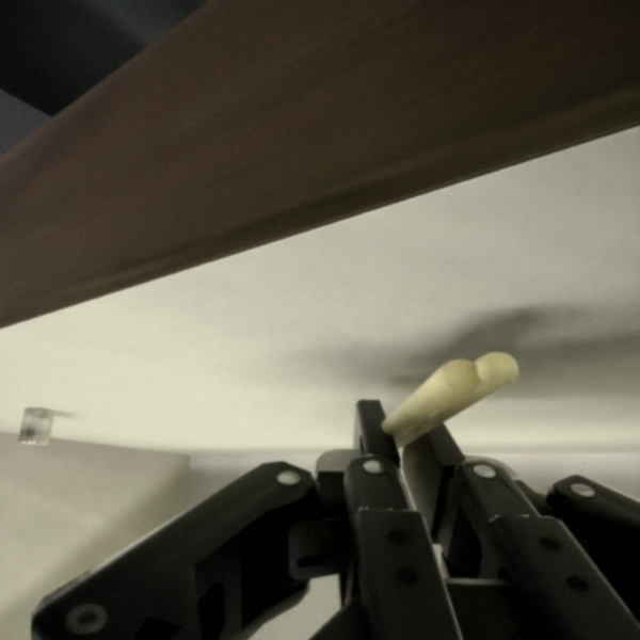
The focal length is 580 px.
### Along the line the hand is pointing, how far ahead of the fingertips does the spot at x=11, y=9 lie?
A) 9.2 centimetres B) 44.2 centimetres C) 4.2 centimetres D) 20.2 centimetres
D)

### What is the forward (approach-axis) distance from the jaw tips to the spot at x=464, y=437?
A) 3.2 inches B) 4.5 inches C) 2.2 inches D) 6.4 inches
B)

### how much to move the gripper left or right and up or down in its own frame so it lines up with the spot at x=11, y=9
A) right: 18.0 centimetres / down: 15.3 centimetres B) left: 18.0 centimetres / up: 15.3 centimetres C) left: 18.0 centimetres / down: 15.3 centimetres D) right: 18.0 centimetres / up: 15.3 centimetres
B)

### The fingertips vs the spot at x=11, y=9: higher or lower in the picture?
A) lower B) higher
A)

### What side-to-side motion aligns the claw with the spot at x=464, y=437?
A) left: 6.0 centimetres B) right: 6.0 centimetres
B)

